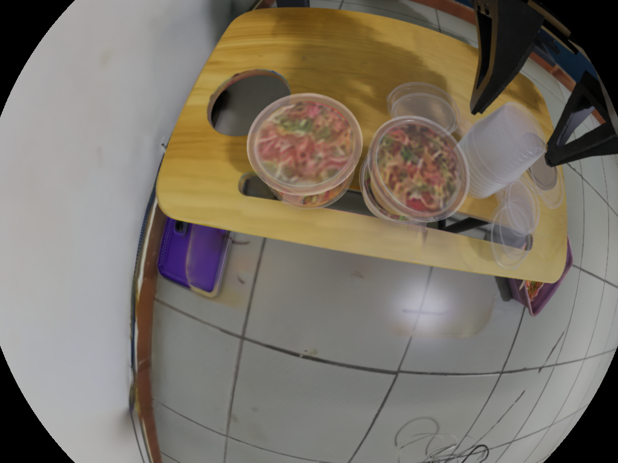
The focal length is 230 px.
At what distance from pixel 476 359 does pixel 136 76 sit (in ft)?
2.67

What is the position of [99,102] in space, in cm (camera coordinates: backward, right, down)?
(-17.6, -28.3, -17.5)

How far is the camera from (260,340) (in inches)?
14.86

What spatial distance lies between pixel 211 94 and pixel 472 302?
0.53 meters

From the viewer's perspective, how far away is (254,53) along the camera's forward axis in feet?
0.59

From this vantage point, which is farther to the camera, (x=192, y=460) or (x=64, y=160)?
(x=192, y=460)

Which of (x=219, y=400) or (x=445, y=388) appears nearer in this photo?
(x=445, y=388)

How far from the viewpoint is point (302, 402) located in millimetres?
362

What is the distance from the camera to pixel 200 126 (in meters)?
0.17

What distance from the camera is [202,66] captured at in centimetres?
34.9

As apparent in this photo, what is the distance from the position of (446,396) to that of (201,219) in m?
0.56

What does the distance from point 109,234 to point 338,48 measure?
16.08 inches

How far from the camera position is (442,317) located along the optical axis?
0.35m

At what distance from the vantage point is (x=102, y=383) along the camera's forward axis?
0.23 metres

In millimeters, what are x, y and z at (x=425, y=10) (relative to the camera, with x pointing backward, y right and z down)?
(-408, 376, -712)

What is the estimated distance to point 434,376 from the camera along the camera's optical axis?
345 millimetres

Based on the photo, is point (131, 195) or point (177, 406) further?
point (177, 406)
